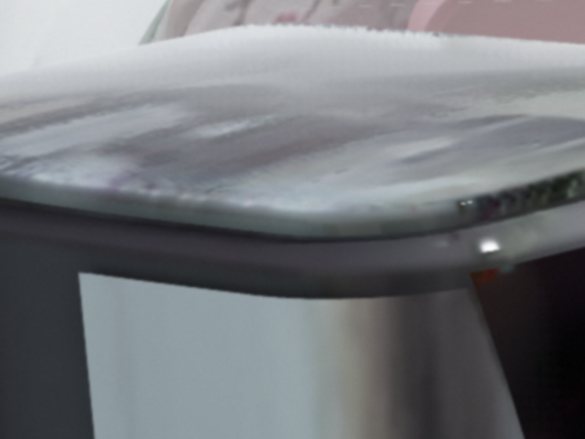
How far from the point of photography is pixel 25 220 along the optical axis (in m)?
0.754

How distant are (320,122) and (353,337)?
83mm

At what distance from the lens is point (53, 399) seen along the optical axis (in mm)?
754

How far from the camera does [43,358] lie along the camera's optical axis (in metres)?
0.754

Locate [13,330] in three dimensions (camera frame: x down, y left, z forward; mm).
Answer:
(24, 59, 760)

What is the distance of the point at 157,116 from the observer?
0.787 metres

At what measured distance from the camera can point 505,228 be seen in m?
0.699

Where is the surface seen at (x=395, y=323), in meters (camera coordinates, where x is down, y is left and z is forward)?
(0.020, -0.020, 0.690)

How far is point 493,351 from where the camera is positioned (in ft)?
2.280

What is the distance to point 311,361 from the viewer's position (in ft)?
2.284

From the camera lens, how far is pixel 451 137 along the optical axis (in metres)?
0.741

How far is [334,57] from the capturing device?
83.8 centimetres

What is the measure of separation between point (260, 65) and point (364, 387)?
0.158 meters

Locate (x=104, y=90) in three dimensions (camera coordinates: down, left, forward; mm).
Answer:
(-30, 43, 821)
